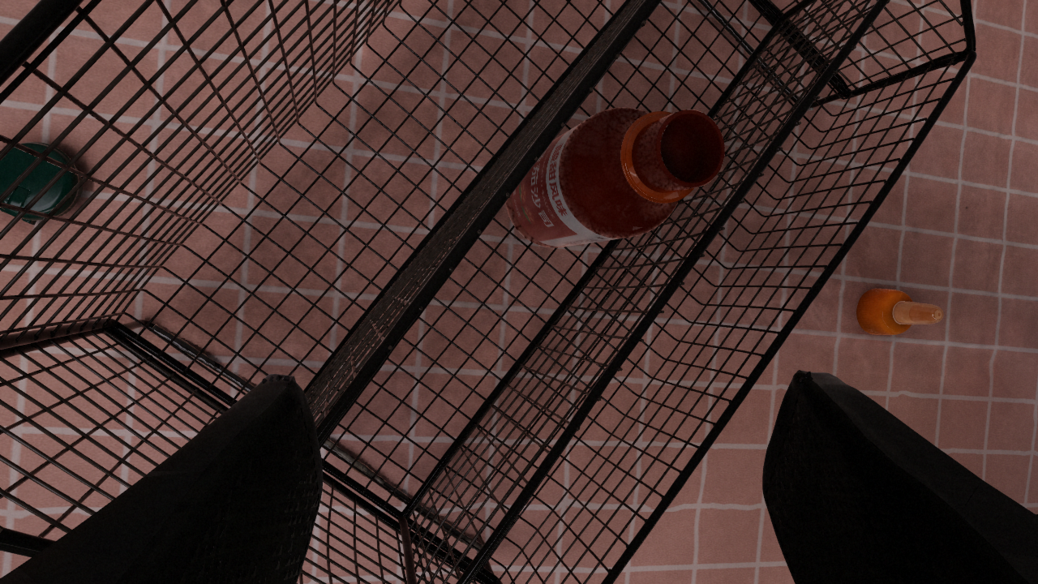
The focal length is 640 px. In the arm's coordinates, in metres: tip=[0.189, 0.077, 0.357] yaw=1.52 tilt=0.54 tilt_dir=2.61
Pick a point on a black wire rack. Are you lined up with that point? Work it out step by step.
Black wire rack: at (606, 53)
Spot straight below the gripper: (393, 315)
Offset right in the picture ≈ 0.044 m
Offset up in the picture ≈ 0.083 m
Picture right, in the arm's axes = (cos(yaw), sin(yaw)) = (cos(1.52), sin(1.52)) = (0.051, 0.999)
Picture up, in the arm's axes = (-sin(yaw), cos(yaw)) = (-0.999, 0.051)
Move = offset right * picture right + offset up * picture up = 0.044 * (0.051, 0.999) + 0.083 * (-0.999, 0.051) = (-0.081, 0.048) m
Goal = tip + move = (0.189, 0.077) + (-0.081, 0.048) = (0.108, 0.125) m
Length of the move = sqrt((-0.081)^2 + 0.048^2) = 0.094 m
Lined up (within 0.02 m)? 0.094 >= 0.02, so no
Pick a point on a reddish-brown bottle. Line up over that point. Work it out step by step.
Reddish-brown bottle: at (671, 152)
Spot straight below the gripper: (393, 315)
Offset right in the picture ≈ 0.079 m
Offset up in the picture ≈ 0.063 m
Picture right, in the arm's axes = (cos(yaw), sin(yaw)) = (cos(1.52), sin(1.52)) = (0.051, 0.999)
Picture up, in the arm's axes = (-sin(yaw), cos(yaw)) = (-0.999, 0.051)
Move = offset right * picture right + offset up * picture up = 0.079 * (0.051, 0.999) + 0.063 * (-0.999, 0.051) = (-0.059, 0.082) m
Goal = tip + move = (0.189, 0.077) + (-0.059, 0.082) = (0.130, 0.159) m
Length of the move = sqrt((-0.059)^2 + 0.082^2) = 0.101 m
Lined up before moving (within 0.02 m)? 0.101 >= 0.02, so no
